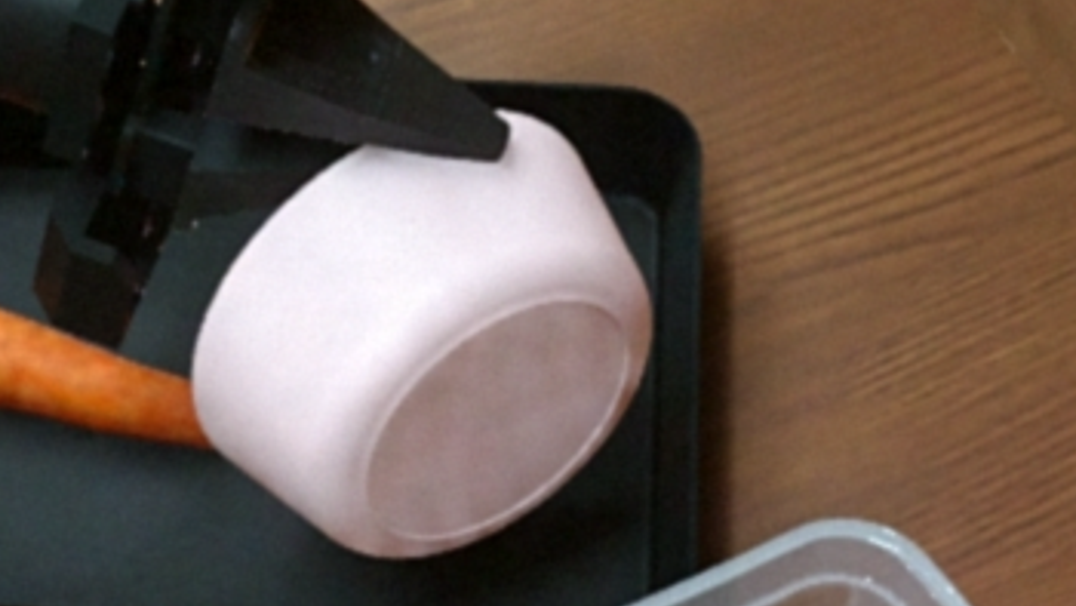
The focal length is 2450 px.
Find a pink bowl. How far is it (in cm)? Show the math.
Position in the image: (462, 293)
Opposite edges: (273, 494), (590, 178)
Span in the image = √((590 - 273)² + (494 - 178)²) = 448 px
Physical span ≈ 10.9 cm
Distance from the camera = focal length × physical span / span in the image = 2450 × 10.9 / 448 = 59.6 cm
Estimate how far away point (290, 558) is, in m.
0.68
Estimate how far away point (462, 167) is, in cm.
58.4
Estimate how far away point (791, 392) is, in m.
0.71
